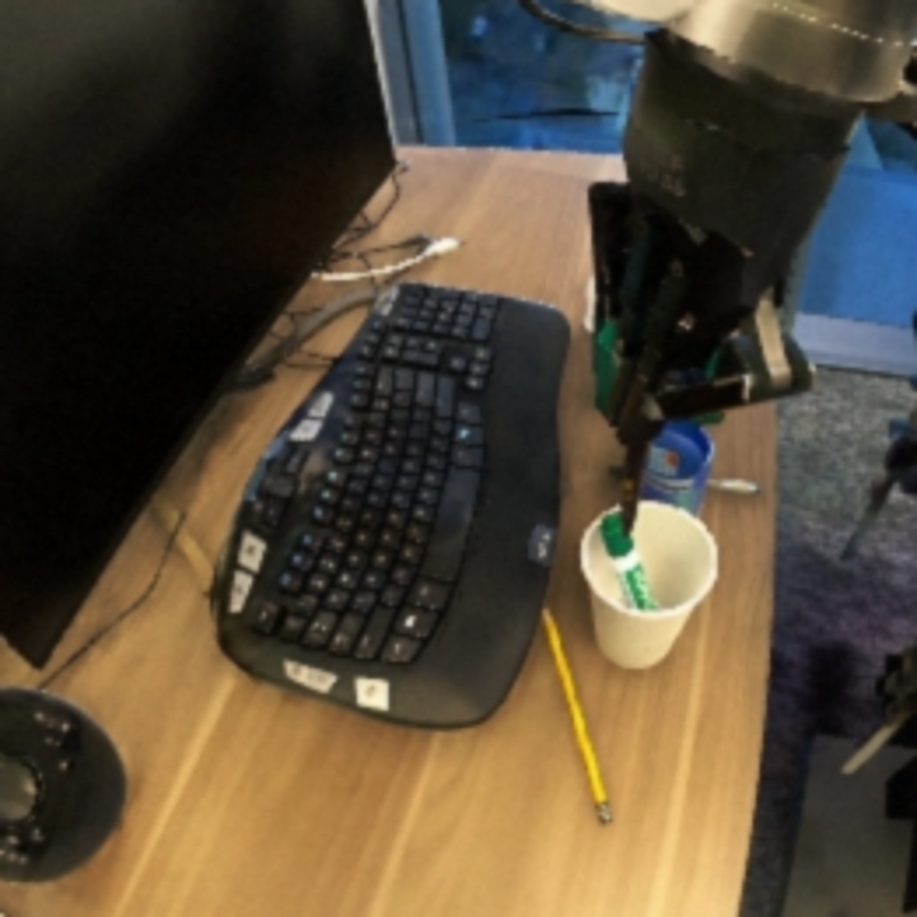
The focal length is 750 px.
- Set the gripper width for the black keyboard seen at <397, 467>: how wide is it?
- approx. 10.0 inches
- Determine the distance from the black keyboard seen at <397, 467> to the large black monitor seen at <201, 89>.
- approx. 13.8 inches
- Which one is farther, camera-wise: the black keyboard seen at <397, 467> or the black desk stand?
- the black keyboard
